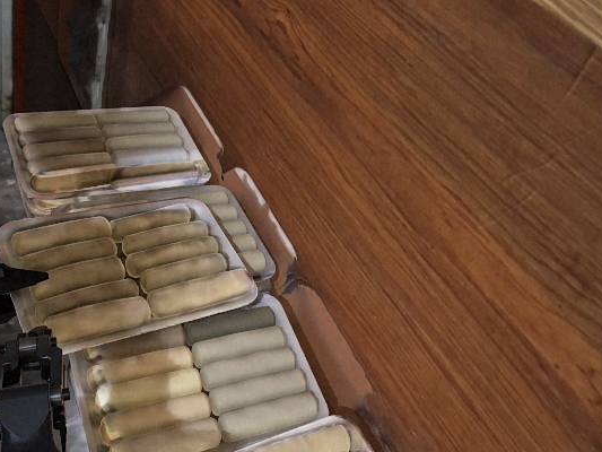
Of the spot at [289, 356] and the spot at [88, 155], the one in front from the camera's view is the spot at [289, 356].
Of the spot at [14, 158] and the spot at [137, 396], the one in front from the camera's view is the spot at [137, 396].
The distance of the spot at [97, 241] from the spot at [88, 155] is about 6.2 in.
